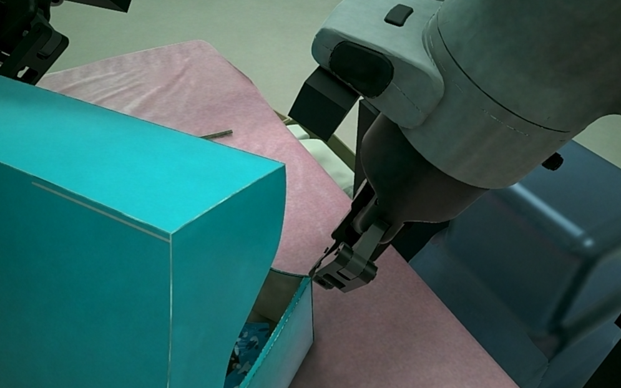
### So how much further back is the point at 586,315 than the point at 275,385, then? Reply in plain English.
The front-to-back separation from the point at 275,385 back to the point at 586,315 is 26.3 centimeters.

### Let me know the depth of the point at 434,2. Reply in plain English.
Along the camera's viewing axis, the point at 434,2 is 25.6 centimeters out.

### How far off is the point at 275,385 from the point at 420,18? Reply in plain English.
A straight line from the point at 420,18 to the point at 275,385 would be 29.8 centimeters long.

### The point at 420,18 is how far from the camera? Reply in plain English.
In camera coordinates, the point at 420,18 has a depth of 24.0 centimeters.

